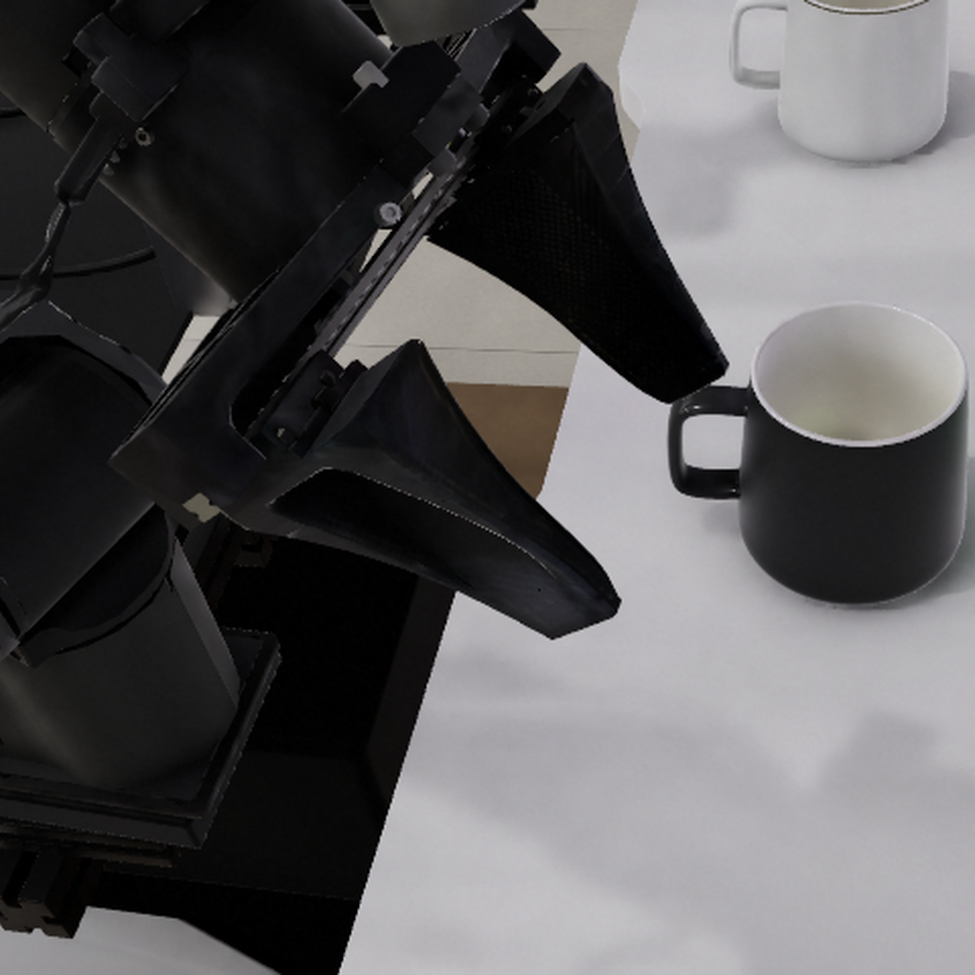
For a 300 millimetres opening, is the black cup at (831,521) narrow enough?

yep

Need the farther of the black cup at (831,521) and the white cup at (839,74) from the camera.

the white cup

